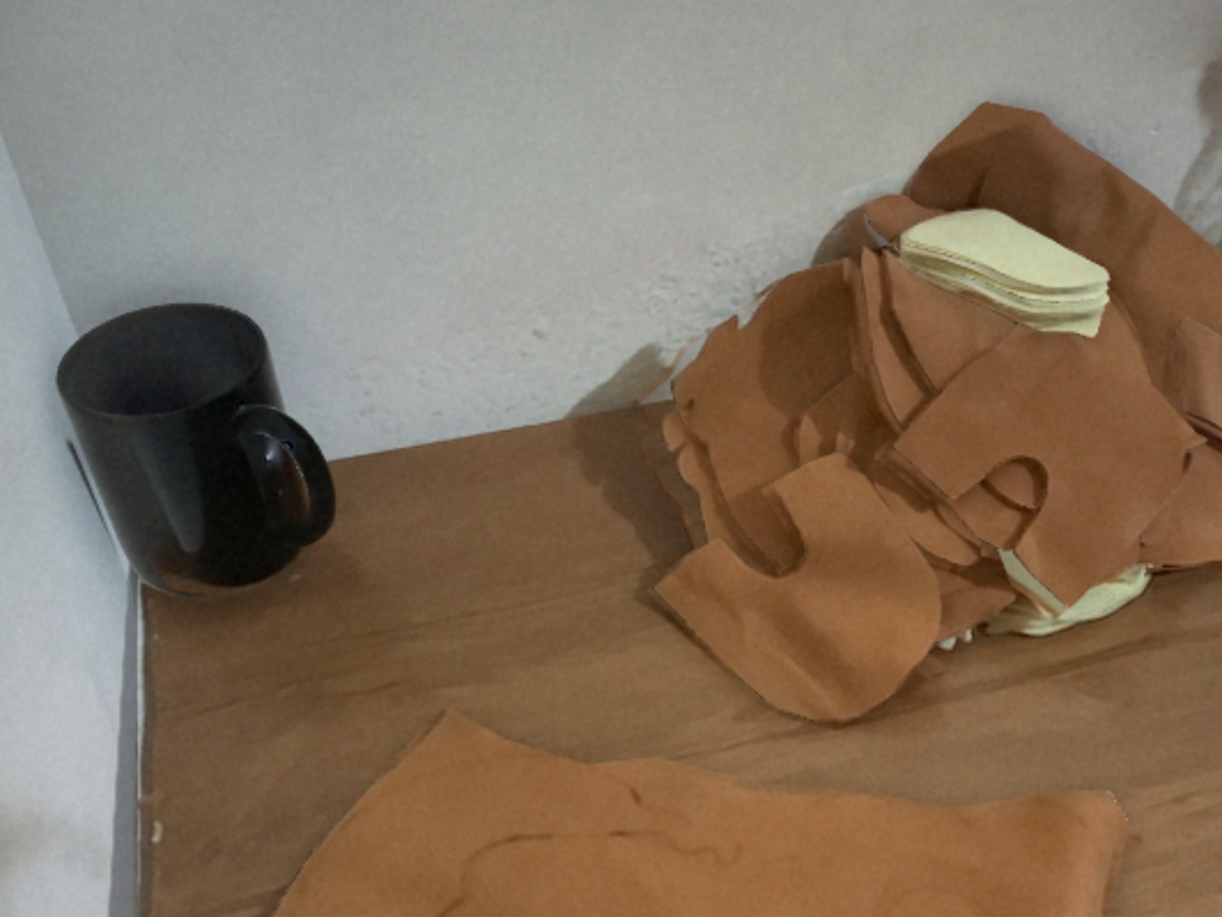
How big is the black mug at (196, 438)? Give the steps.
Physical span ≈ 12.9 cm
Opposite edges: (144, 308), (256, 585)
Span in pixels = sqrt((256 - 144)^2 + (585 - 308)^2) = 299 px
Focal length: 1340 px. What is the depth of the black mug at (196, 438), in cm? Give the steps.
Distance from the camera = focal length * physical span / span in pixels = 1340 * 12.9 / 299 = 57.8 cm
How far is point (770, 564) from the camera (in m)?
0.59
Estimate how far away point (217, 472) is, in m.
0.55
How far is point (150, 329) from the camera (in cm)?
58.5
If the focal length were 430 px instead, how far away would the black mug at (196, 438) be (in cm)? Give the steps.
Distance from the camera = focal length * physical span / span in pixels = 430 * 12.9 / 299 = 18.6 cm
